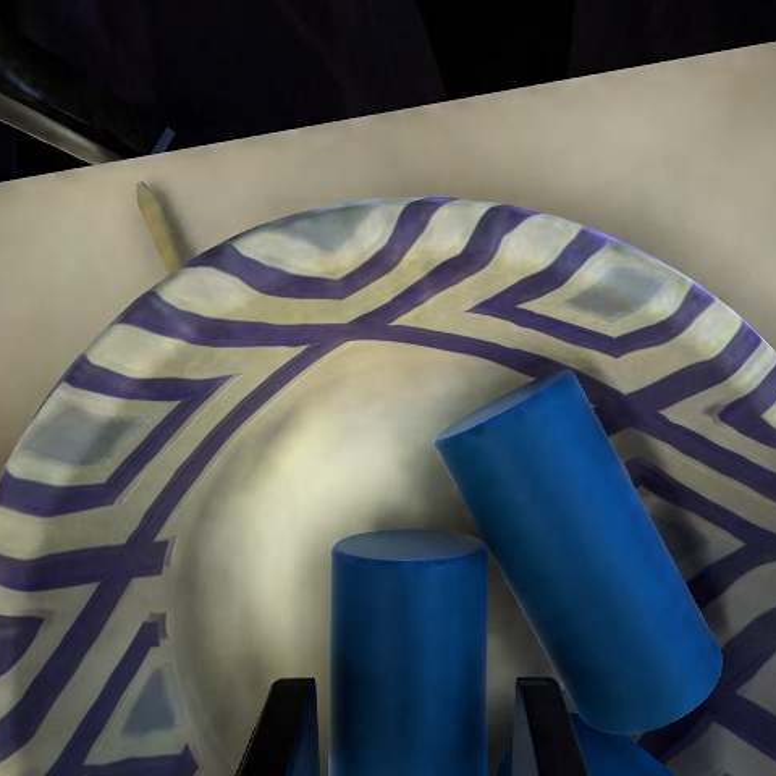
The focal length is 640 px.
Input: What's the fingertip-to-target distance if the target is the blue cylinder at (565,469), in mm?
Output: 49 millimeters
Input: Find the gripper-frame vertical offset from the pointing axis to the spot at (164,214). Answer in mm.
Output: 87 millimeters up
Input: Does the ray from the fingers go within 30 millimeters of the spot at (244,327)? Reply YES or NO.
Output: NO
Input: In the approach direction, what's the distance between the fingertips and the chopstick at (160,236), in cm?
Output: 6.0 centimeters
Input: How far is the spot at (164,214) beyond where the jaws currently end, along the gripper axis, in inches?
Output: 2.5 inches
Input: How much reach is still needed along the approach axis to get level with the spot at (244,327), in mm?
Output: 8 millimeters
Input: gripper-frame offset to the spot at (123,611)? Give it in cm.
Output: 5.2 centimeters left / 1.4 centimeters up / 0.9 centimeters forward
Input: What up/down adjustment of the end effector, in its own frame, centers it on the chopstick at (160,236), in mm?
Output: 82 millimeters up
